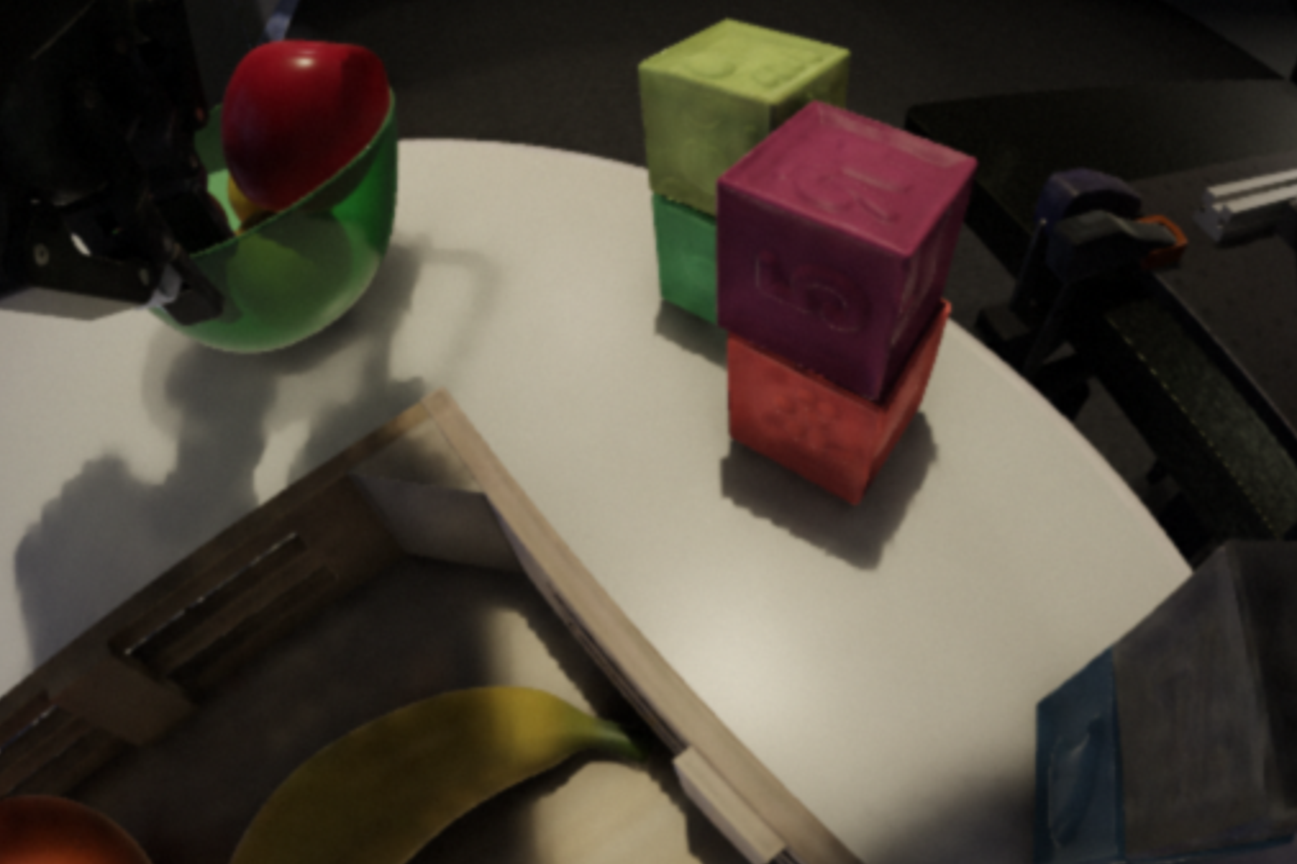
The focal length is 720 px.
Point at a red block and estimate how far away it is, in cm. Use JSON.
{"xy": [852, 429], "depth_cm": 21.7}
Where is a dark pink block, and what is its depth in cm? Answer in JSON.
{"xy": [811, 234], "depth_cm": 17.5}
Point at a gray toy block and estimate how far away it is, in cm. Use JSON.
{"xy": [1267, 714], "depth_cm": 8.8}
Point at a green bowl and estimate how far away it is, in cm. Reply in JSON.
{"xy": [334, 262], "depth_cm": 24.9}
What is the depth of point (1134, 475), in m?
1.510
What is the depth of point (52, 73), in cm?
11.3
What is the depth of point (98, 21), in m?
0.129
